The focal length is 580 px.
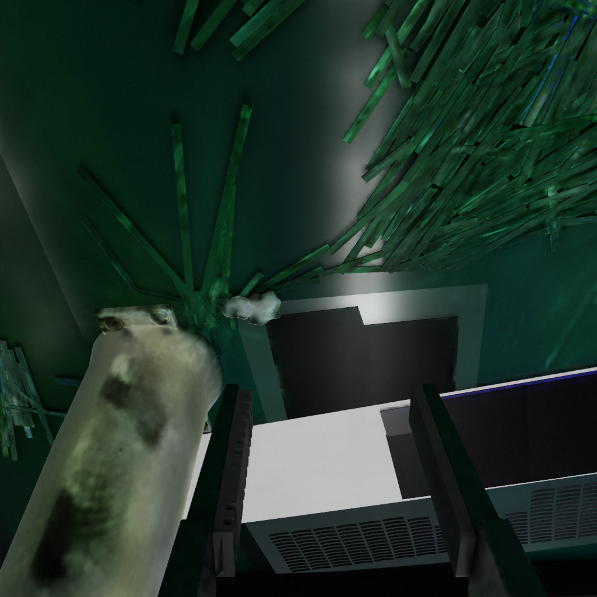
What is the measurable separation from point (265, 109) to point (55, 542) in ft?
0.577

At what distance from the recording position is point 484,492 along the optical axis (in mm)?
124

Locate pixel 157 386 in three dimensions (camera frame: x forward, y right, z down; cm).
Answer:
(26.6, -6.5, 4.0)

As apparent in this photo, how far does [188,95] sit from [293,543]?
34.9cm

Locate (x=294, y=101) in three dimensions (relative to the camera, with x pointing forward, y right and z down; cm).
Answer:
(21.7, -0.1, -7.4)

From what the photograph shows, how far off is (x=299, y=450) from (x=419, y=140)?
0.698ft

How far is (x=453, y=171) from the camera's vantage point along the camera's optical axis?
234 millimetres

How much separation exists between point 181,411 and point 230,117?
133 millimetres

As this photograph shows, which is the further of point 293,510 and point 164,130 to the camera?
point 293,510

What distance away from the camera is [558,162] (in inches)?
9.10

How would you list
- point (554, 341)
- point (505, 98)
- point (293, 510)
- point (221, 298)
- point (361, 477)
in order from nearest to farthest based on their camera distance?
point (505, 98), point (221, 298), point (554, 341), point (361, 477), point (293, 510)

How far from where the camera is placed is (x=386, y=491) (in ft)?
1.292

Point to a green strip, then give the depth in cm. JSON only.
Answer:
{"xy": [434, 140], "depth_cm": 22.3}

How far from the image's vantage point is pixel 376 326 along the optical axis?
0.956 feet

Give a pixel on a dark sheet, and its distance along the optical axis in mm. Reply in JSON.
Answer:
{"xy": [297, 382], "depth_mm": 320}

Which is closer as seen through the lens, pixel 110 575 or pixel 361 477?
pixel 110 575

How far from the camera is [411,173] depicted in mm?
233

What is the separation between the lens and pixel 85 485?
0.225m

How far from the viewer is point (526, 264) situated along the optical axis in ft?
0.880
